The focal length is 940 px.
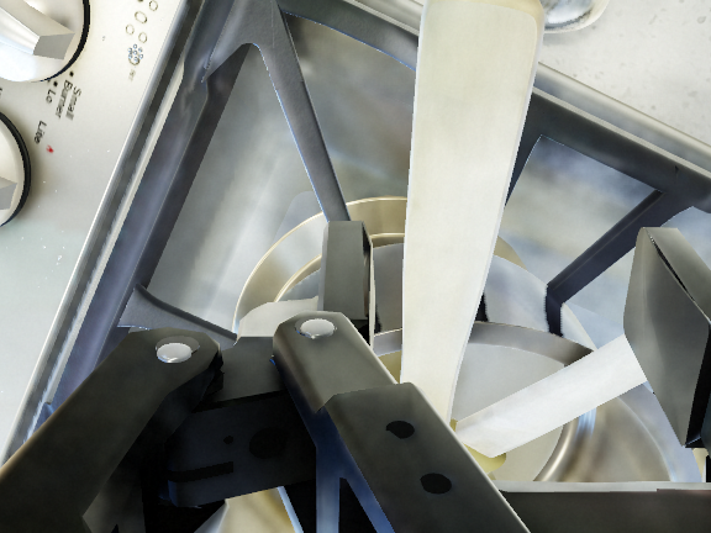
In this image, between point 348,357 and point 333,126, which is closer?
point 348,357

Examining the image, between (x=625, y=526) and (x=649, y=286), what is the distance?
69 millimetres

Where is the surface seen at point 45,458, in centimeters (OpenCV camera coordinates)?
(-3.3, 2.0, 9.9)

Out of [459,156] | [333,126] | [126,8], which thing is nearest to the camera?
[459,156]

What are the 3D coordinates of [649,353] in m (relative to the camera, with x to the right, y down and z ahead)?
(0.050, 0.015, 0.159)

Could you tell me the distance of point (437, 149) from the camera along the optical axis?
213mm

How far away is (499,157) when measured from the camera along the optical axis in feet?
0.692

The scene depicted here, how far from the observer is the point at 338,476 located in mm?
102

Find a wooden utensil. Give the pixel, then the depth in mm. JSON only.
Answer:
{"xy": [495, 83], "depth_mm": 196}

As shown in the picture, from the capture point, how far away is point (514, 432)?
1.009 feet

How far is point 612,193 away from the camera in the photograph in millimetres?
403

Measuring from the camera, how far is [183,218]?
41.3 centimetres

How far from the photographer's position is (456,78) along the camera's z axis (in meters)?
0.198

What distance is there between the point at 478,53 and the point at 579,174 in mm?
218

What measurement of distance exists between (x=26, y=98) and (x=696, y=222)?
28.6cm

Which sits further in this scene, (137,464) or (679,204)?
(679,204)

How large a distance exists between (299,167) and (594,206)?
0.444 feet

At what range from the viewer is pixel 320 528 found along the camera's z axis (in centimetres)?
11.2
